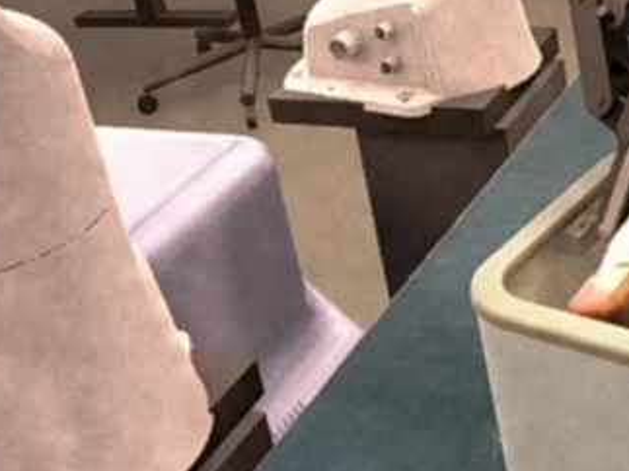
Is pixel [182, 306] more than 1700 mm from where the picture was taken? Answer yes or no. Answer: no
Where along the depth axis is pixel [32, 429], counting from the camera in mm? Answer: Maybe 566 mm.
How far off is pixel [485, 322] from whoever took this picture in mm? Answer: Close to 419 mm.
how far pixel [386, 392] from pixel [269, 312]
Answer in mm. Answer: Around 294 mm, point to point.
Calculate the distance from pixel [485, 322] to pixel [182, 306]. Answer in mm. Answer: Straight line: 451 mm.
